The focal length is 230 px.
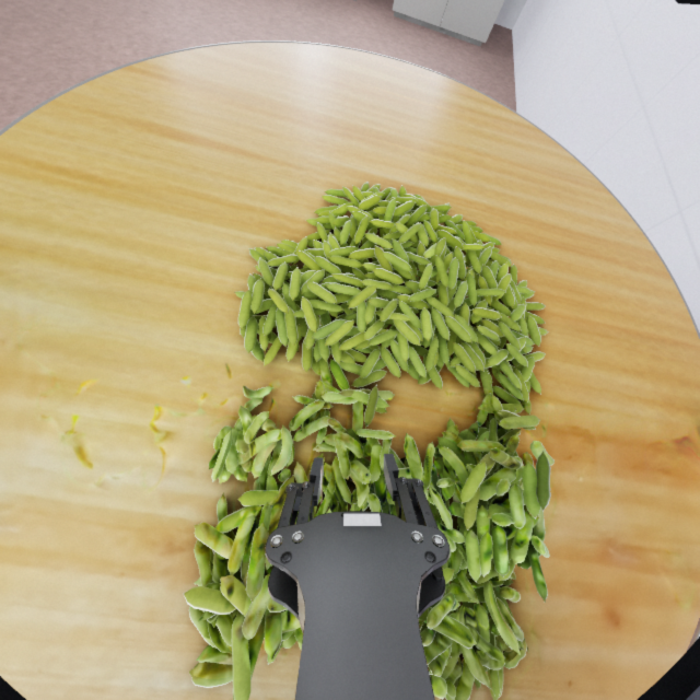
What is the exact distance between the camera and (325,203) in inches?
14.94

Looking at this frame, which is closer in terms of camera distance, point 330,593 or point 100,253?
point 330,593

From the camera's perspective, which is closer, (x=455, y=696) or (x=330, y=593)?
(x=330, y=593)

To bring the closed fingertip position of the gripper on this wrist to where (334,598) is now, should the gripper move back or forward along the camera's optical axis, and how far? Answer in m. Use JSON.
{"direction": "back", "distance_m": 0.093}

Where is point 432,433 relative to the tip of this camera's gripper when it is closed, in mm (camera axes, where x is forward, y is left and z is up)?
(108, -102, -14)

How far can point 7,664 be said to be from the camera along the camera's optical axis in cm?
18.9

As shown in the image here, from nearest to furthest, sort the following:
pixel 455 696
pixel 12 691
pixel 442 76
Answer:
pixel 12 691 → pixel 455 696 → pixel 442 76

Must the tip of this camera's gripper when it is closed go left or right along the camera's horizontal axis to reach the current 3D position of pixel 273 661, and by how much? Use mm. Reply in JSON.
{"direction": "left", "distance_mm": 72}

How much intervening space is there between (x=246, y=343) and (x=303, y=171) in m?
0.325

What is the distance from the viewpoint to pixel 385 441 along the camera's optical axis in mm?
250

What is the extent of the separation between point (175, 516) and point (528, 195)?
29.46 inches

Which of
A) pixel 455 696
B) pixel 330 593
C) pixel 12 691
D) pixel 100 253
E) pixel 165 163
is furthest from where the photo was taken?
pixel 165 163

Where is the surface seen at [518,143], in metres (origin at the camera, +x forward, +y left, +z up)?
(0.507, -0.371, 0.452)

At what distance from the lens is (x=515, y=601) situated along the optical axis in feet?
0.796

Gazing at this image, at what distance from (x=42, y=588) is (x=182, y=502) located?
0.119 meters

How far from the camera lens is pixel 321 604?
90mm

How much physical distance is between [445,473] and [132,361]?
38.0 centimetres

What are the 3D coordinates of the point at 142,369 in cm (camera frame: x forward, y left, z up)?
(26.8, 24.0, -2.2)

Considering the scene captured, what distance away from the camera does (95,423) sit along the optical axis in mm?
246

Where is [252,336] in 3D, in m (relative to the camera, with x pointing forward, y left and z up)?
(0.274, 0.116, 0.016)

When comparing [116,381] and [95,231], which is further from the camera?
[95,231]

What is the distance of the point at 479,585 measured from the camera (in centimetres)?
24.1

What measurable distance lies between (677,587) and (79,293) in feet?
2.662

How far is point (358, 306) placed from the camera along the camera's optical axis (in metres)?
0.298

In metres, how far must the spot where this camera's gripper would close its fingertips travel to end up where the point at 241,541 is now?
0.133

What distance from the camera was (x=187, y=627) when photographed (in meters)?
0.210

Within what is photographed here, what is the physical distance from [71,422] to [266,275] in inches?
10.19
